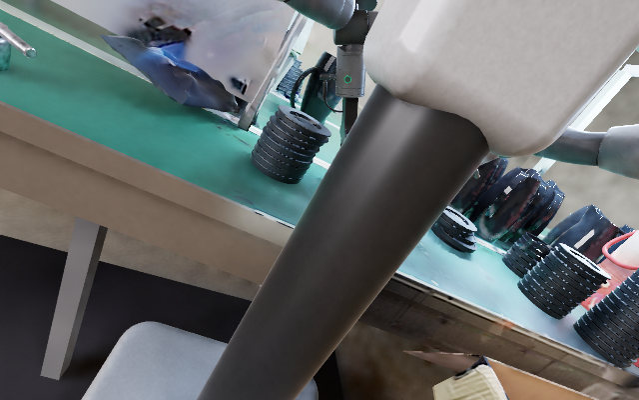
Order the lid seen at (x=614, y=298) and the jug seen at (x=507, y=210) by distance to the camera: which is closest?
lid
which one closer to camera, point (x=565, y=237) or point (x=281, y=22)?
point (x=281, y=22)
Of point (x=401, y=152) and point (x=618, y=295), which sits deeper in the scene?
point (x=618, y=295)
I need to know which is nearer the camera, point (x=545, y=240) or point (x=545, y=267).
point (x=545, y=267)
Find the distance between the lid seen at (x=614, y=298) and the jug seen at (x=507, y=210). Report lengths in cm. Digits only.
32.1
